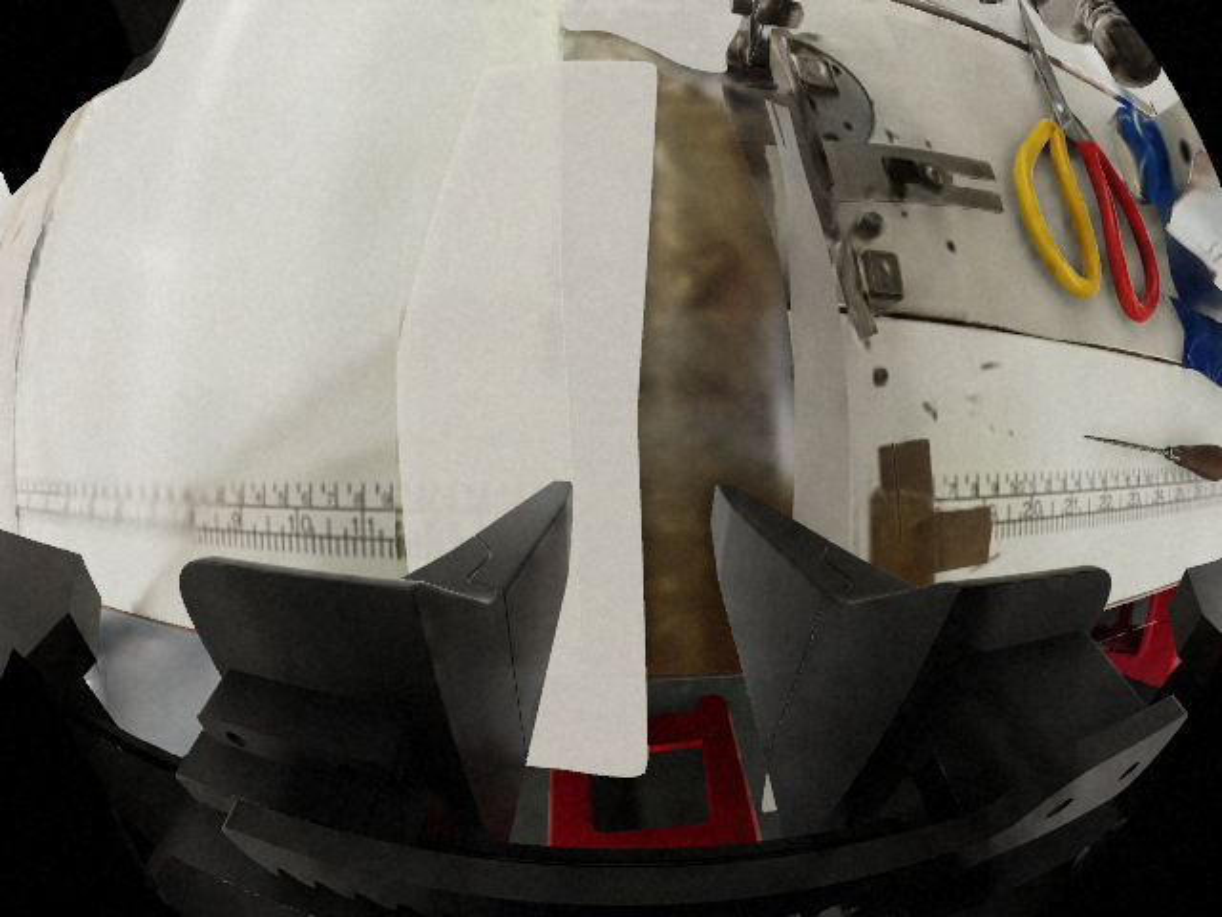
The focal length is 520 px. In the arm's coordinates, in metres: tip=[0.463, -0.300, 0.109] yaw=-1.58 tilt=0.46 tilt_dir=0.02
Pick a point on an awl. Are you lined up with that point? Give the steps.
Awl: pixel (1194, 453)
Spot straight below the gripper: (637, 500)
Gap right in the image ≈ 0.268 m
Gap up in the image ≈ 0.019 m
Image right, in the arm's axes = (cos(yaw), sin(yaw)) = (cos(-1.58), sin(-1.58)) = (-0.009, -1.000)
Image up, in the arm's axes = (-sin(yaw), cos(yaw)) = (1.000, -0.009)
Move = gap right · image right + gap up · image up = 0.268 · (-0.009, -1.000) + 0.019 · (1.000, -0.009) = (0.017, -0.268) m
Goal = tip + move = (0.463, -0.300) + (0.017, -0.268) = (0.480, -0.568) m
Distance to move = √(0.017² + (-0.268)²) = 0.269 m
Lined up (within 0.02 m)? 0.269 ≥ 0.02, so no
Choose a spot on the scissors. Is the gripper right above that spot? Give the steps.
Scissors: pixel (1058, 266)
Spot straight below the gripper: (637, 500)
Gap right in the image ≈ 0.167 m
Gap up in the image ≈ 0.091 m
Image right, in the arm's axes = (cos(yaw), sin(yaw)) = (cos(-1.58), sin(-1.58)) = (-0.009, -1.000)
Image up, in the arm's axes = (-sin(yaw), cos(yaw)) = (1.000, -0.009)
Move = gap right · image right + gap up · image up = 0.167 · (-0.009, -1.000) + 0.091 · (1.000, -0.009) = (0.089, -0.168) m
Goal = tip + move = (0.463, -0.300) + (0.089, -0.168) = (0.552, -0.468) m
Distance to move = √(0.089² + (-0.168)²) = 0.190 m
Lined up (within 0.02 m)? 0.190 ≥ 0.02, so no
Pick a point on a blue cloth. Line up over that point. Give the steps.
Blue cloth: pixel (1188, 356)
Spot straight below the gripper: (637, 500)
Gap right in the image ≈ 0.294 m
Gap up in the image ≈ 0.073 m
Image right, in the arm's axes = (cos(yaw), sin(yaw)) = (cos(-1.58), sin(-1.58)) = (-0.009, -1.000)
Image up, in the arm's axes = (-sin(yaw), cos(yaw)) = (1.000, -0.009)
Move = gap right · image right + gap up · image up = 0.294 · (-0.009, -1.000) + 0.073 · (1.000, -0.009) = (0.070, -0.295) m
Goal = tip + move = (0.463, -0.300) + (0.070, -0.295) = (0.533, -0.595) m
Distance to move = √(0.070² + (-0.295)²) = 0.303 m
Lined up to begin with (within 0.02 m)? 0.303 ≥ 0.02, so no
